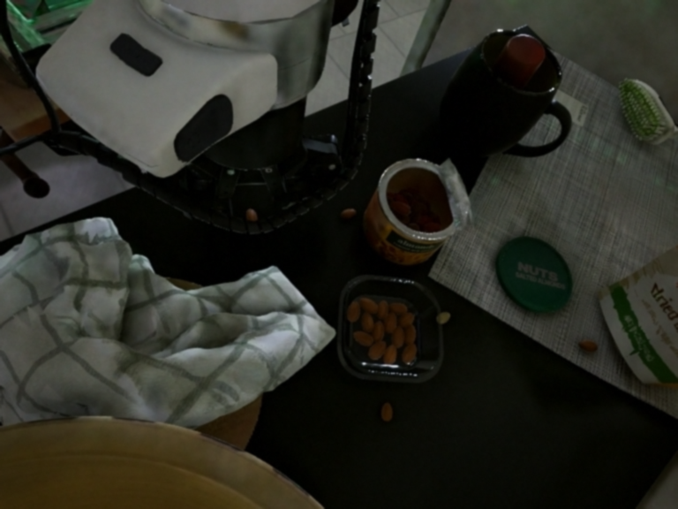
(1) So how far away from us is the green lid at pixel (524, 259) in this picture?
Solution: 407 millimetres
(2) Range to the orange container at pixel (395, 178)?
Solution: 387 millimetres
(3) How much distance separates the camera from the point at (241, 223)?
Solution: 278 millimetres
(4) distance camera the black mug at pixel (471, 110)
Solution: 389 millimetres
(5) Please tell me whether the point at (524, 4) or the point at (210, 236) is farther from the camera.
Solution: The point at (524, 4)
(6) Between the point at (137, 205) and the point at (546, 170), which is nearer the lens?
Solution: The point at (137, 205)
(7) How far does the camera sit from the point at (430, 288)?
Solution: 383 millimetres
